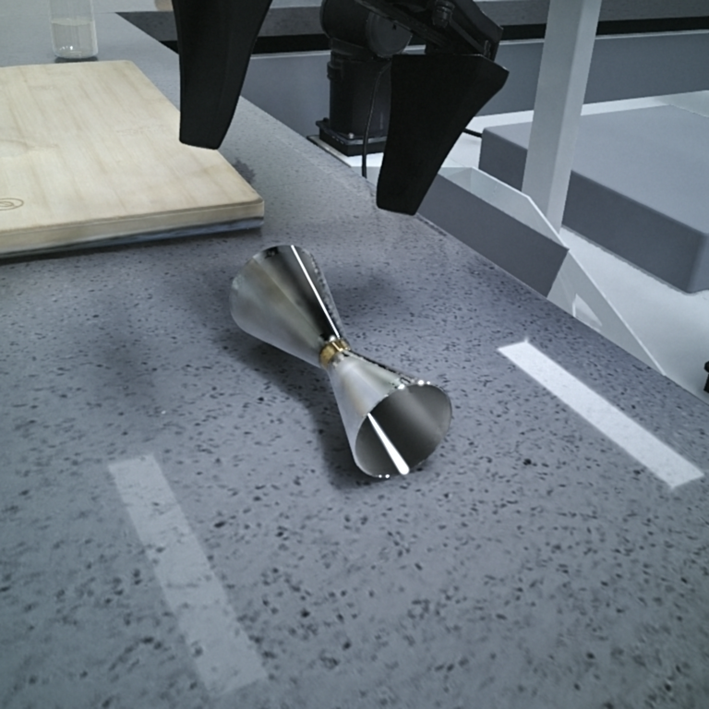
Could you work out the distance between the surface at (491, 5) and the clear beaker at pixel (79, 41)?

0.749 m

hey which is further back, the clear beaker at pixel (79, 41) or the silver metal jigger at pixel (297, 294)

the clear beaker

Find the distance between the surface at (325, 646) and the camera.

0.245 m

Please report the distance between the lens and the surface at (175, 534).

0.282 m

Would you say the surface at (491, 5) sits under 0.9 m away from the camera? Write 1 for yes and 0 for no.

0

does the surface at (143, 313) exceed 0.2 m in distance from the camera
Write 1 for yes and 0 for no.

1

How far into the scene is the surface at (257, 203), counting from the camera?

0.491 m

